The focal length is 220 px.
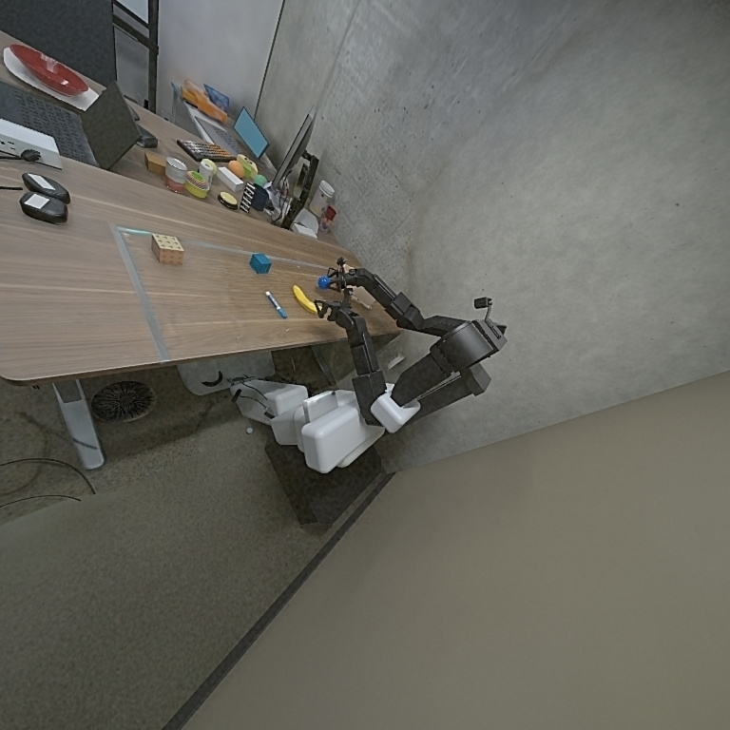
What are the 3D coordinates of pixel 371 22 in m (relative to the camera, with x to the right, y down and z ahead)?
(0.037, -2.027, 1.295)

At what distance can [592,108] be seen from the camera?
862mm

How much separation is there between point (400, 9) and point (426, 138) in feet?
2.226

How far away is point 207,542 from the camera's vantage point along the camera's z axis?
1.022m

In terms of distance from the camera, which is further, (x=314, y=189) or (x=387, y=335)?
(x=314, y=189)

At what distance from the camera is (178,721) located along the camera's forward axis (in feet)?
2.380

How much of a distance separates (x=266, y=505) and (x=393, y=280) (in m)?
1.588

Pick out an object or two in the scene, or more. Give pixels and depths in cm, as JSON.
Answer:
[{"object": "round floor vent", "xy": [112, 403], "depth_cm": 105.1}, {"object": "keyboard", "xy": [198, 154], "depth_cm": 112.8}, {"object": "patterned cube", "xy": [172, 254], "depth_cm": 65.7}, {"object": "red bowl", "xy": [48, 72], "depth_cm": 80.5}]

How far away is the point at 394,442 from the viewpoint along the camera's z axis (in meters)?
1.757

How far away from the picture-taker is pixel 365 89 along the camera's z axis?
4.550ft

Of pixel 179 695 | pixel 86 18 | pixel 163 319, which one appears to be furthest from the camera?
pixel 86 18

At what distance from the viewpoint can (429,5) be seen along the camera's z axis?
1.114 m

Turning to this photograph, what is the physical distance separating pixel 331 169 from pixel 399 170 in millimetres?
621

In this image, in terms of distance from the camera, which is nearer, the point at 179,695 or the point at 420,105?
the point at 179,695

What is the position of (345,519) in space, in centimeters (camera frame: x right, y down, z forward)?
(-13.0, 103.2, 146.3)

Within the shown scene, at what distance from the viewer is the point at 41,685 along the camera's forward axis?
660 mm

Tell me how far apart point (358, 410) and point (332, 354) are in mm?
1257

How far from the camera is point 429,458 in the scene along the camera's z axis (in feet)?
5.230
